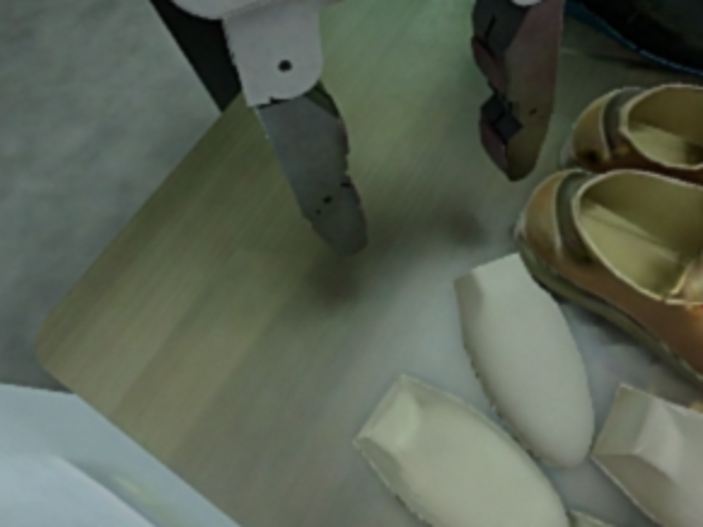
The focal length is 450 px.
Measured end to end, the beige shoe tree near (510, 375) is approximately 0.144 m.
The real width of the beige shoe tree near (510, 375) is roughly 0.073 m.
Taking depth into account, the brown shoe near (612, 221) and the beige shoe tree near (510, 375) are 0.150 m apart.
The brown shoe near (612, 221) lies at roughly 0.359 m from the camera.
